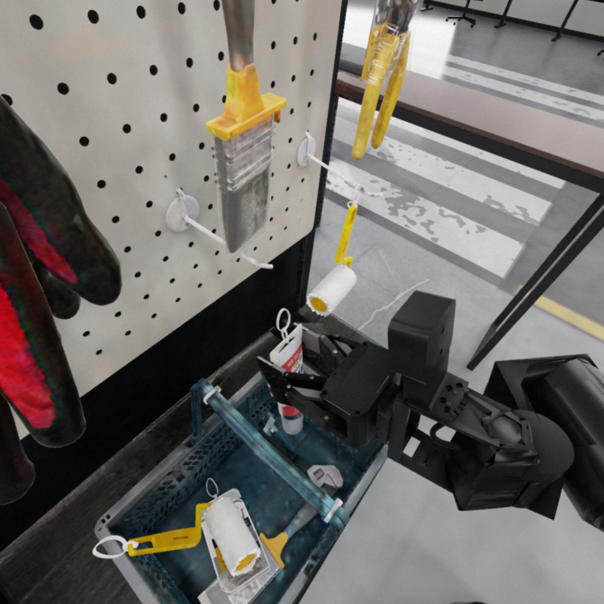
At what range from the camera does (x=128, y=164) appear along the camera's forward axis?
241 mm

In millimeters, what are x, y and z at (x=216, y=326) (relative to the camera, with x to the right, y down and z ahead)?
(-141, 40, 555)

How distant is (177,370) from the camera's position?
0.54 m

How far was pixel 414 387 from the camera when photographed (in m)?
0.24

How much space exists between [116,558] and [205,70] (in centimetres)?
44.7

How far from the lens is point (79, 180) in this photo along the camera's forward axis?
221 millimetres

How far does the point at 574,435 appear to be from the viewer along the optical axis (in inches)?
9.84

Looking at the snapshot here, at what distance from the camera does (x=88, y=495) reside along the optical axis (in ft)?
1.62

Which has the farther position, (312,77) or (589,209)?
(589,209)

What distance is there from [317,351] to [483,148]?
98.7 cm

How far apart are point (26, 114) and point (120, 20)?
0.07 metres

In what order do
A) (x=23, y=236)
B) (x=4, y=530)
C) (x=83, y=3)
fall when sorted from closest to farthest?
1. (x=23, y=236)
2. (x=83, y=3)
3. (x=4, y=530)

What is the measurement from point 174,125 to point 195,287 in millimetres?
167

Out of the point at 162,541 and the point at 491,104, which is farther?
the point at 491,104

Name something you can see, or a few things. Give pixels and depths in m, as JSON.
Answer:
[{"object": "yellow handled pliers", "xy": [384, 63], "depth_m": 0.266}, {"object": "yellow handled paint roller", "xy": [235, 550], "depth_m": 0.407}, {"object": "paint brush", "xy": [237, 159], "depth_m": 0.193}]

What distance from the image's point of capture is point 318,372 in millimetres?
658

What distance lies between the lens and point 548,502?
238 mm

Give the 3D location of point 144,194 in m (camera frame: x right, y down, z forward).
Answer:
(-0.122, -0.083, 0.262)
